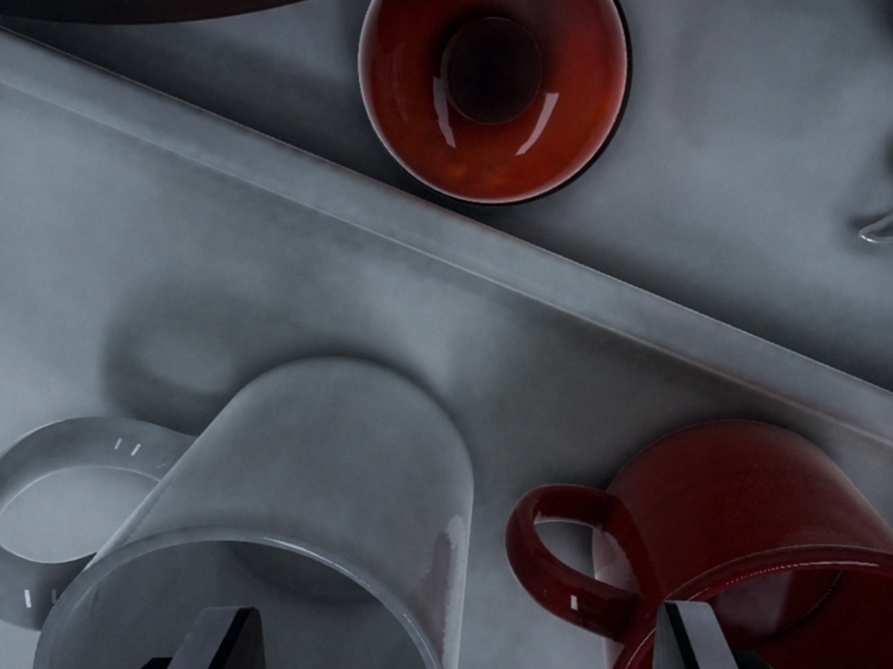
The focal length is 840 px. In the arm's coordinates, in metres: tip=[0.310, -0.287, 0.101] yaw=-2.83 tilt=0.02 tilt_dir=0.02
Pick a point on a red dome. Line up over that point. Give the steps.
Red dome: pixel (480, 107)
Going straight down, the gripper lands at: (486, 354)
Gap right in the picture ≈ 0.001 m
Gap up in the picture ≈ 0.070 m
Picture right, in the arm's axes = (cos(yaw), sin(yaw)) = (cos(-2.83), sin(-2.83)) = (-0.952, -0.307)
Picture up, in the arm's axes = (-sin(yaw), cos(yaw)) = (0.307, -0.952)
Move = gap right × picture right + gap up × picture up = 0.001 × (-0.952, -0.307) + 0.070 × (0.307, -0.952) = (0.021, -0.067) m
Goal = tip + move = (0.310, -0.287) + (0.021, -0.067) = (0.331, -0.354) m
Distance to move = √(0.021² + (-0.067)²) = 0.070 m
Lined up before moving (within 0.02 m)? 0.070 ≥ 0.02, so no
